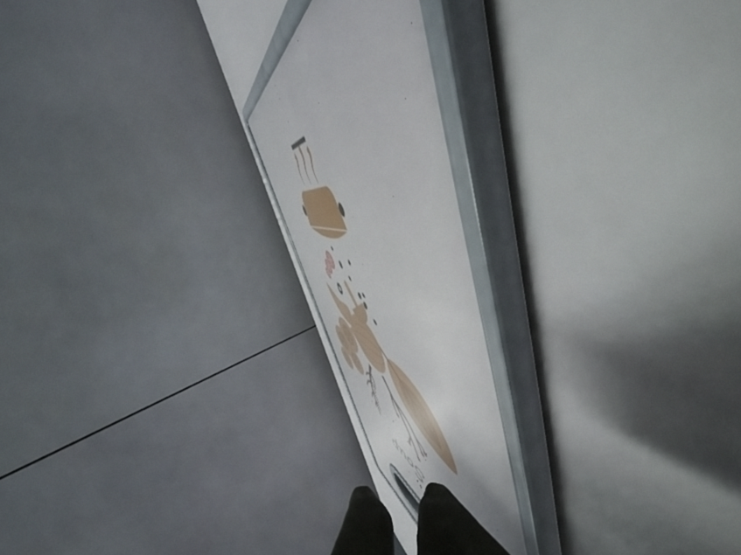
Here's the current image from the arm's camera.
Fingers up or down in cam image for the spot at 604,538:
Down.
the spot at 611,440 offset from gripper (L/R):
Right: 2.2 inches.
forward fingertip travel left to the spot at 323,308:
7.9 inches.
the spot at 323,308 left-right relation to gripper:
Left.
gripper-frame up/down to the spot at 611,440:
Up: 0.6 inches.
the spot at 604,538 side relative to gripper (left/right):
Right.
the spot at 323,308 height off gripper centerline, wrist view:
Up: 1.3 inches.
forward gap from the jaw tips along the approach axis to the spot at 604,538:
1.0 inches.
